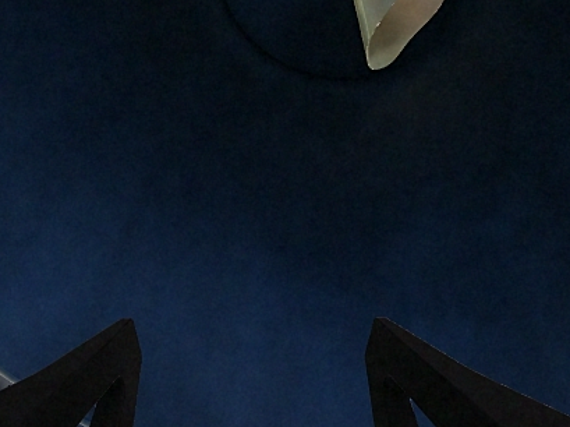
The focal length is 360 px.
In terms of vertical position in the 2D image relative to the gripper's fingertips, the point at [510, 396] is further down.
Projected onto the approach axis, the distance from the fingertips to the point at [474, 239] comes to 13.2 centimetres.
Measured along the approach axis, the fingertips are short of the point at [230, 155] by 22.9 centimetres.
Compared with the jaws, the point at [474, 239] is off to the right.
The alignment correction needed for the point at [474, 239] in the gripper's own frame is 15.8 centimetres right and 3.8 centimetres down.
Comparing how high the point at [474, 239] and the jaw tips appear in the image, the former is higher.
